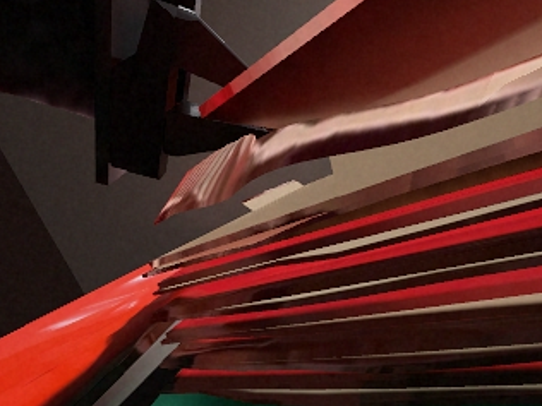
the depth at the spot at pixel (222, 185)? 10.0 cm
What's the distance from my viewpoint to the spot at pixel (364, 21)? 6.9 cm
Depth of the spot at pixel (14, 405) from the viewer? 9.1 cm
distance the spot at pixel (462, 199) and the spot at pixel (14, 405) 17.9 cm
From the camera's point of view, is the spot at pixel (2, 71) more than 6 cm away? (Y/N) Y
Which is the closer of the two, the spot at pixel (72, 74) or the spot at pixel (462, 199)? The spot at pixel (462, 199)
